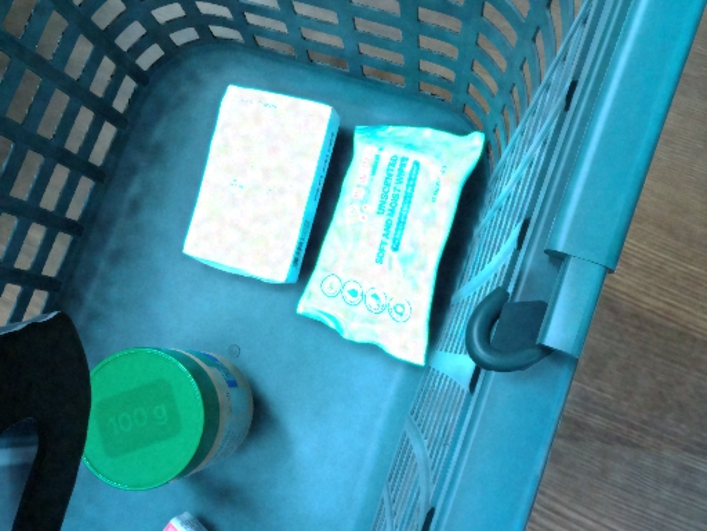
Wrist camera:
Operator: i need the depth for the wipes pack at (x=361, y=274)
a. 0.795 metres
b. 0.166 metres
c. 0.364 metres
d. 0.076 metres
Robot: c
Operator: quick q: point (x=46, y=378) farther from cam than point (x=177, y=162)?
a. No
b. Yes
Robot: a
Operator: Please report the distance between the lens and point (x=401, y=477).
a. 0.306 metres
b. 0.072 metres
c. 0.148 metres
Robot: a
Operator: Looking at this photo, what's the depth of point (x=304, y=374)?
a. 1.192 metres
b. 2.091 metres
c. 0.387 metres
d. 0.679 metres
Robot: c
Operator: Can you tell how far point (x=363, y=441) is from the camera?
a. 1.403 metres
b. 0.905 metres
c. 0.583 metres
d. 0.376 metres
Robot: d
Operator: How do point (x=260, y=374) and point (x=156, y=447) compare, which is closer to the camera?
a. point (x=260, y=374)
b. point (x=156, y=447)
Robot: b
